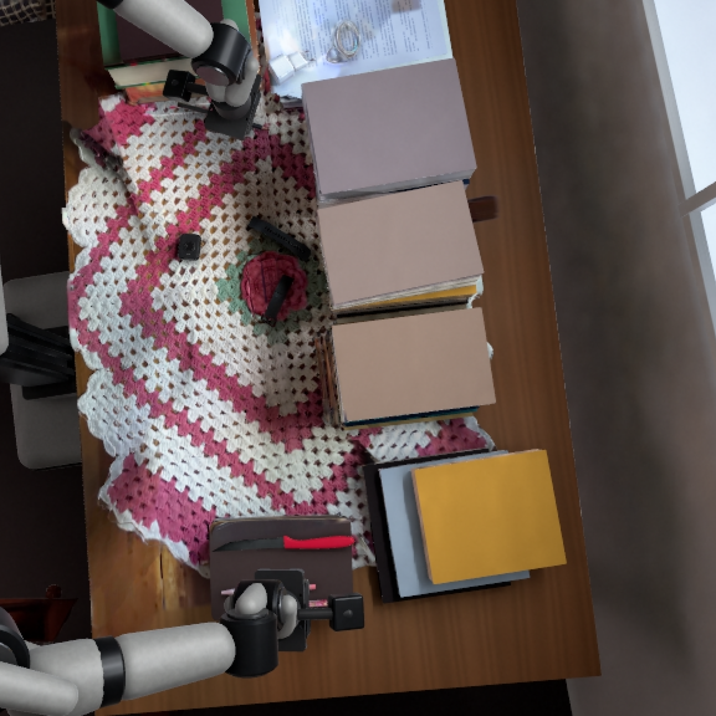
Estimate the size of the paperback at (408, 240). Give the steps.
True size ~ 21.5 cm
Opposite edges: (324, 258), (473, 227)
Size in pixels = sqrt((473 - 324)**2 + (258 - 227)**2) = 152 px
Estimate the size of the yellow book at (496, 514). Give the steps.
True size ~ 20.4 cm
Opposite edges: (420, 526), (555, 505)
Size in pixels = sqrt((555 - 420)**2 + (526 - 505)**2) = 137 px
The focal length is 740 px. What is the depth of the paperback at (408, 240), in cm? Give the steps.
Distance = focal length * true size / size in pixels = 740 * 21.5 / 152 = 104.7 cm
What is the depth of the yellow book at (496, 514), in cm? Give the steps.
Distance = focal length * true size / size in pixels = 740 * 20.4 / 137 = 110.2 cm
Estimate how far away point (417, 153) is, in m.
1.069
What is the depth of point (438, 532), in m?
1.095
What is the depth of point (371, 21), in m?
1.214
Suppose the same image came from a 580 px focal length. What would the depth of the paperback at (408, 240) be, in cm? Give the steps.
Distance = focal length * true size / size in pixels = 580 * 21.5 / 152 = 82.0 cm
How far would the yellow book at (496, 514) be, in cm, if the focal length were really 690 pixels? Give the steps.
Distance = focal length * true size / size in pixels = 690 * 20.4 / 137 = 102.7 cm
